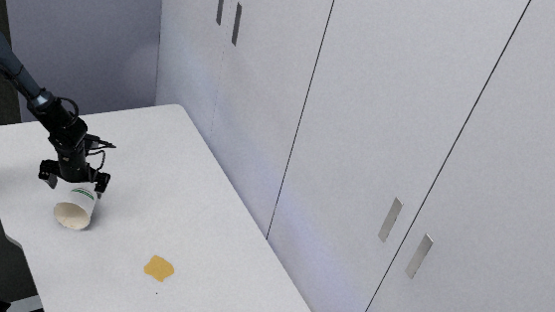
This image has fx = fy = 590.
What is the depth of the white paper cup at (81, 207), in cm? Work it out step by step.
True size ≈ 8.3 cm
Opposite edges: (67, 193), (90, 216)
Size in pixels = √((90 - 67)² + (216 - 193)²) = 33 px
Distance = focal length · true size / size in pixels = 590 · 8.3 / 33 = 148.4 cm
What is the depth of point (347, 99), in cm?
122.5
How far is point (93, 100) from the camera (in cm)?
205.5
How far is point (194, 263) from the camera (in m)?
1.527
